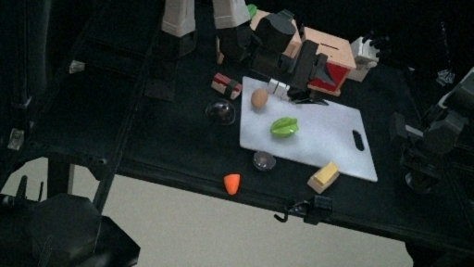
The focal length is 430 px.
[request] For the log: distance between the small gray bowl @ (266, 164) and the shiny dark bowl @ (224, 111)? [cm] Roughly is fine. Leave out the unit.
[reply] 16
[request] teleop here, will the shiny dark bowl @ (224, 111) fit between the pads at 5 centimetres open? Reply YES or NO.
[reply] NO
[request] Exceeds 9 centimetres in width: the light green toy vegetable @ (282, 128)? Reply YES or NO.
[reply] NO
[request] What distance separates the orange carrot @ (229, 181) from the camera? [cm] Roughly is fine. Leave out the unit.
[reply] 87
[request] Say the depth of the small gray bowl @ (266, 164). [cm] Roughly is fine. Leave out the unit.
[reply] 97
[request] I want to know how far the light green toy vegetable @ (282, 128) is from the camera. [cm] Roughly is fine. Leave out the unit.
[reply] 102
